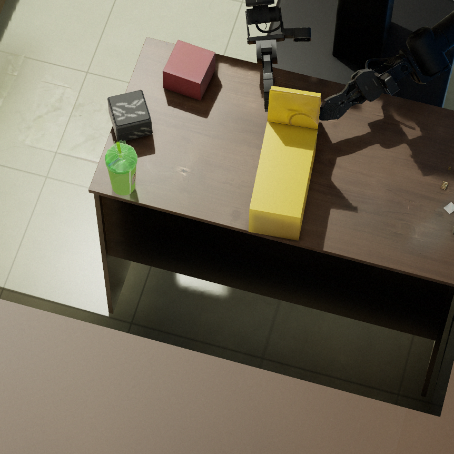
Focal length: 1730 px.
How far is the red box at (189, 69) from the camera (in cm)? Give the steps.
Physical size: about 13.6 cm
Opposite edges: (181, 93), (197, 46)
Apparent size = sqrt((197 - 181)^2 + (93 - 46)^2) = 50 px
Distance from the camera = focal length * physical size / apparent size = 1730 * 13.6 / 50 = 470.6 cm
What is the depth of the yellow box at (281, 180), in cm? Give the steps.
Physical size: about 38.5 cm
Opposite edges: (272, 235), (297, 89)
Apparent size = sqrt((297 - 272)^2 + (235 - 89)^2) = 148 px
Distance from the camera = focal length * physical size / apparent size = 1730 * 38.5 / 148 = 450.0 cm
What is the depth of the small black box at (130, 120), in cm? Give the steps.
Physical size: about 12.4 cm
Opposite edges: (124, 93), (135, 138)
Apparent size = sqrt((135 - 124)^2 + (138 - 93)^2) = 46 px
Distance from the camera = focal length * physical size / apparent size = 1730 * 12.4 / 46 = 466.3 cm
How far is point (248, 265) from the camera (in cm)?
474.7
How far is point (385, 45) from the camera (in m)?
5.35
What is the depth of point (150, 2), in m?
5.83
